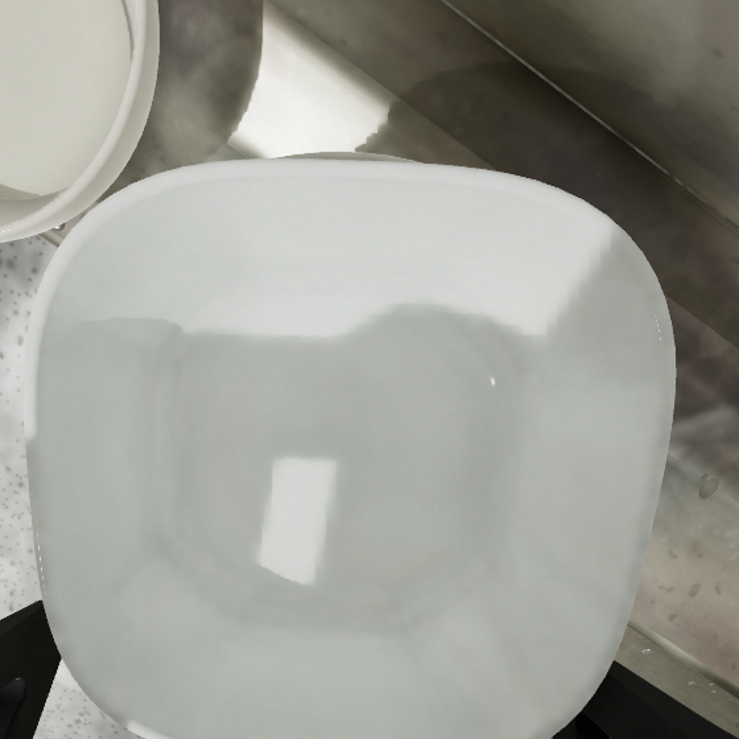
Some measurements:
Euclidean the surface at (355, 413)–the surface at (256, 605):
42 mm
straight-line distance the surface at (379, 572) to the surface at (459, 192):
68 mm
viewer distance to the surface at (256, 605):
96 mm
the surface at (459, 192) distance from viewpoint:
70 mm
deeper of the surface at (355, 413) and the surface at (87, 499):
the surface at (355, 413)
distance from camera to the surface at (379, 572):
100 mm
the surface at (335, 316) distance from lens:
95 mm
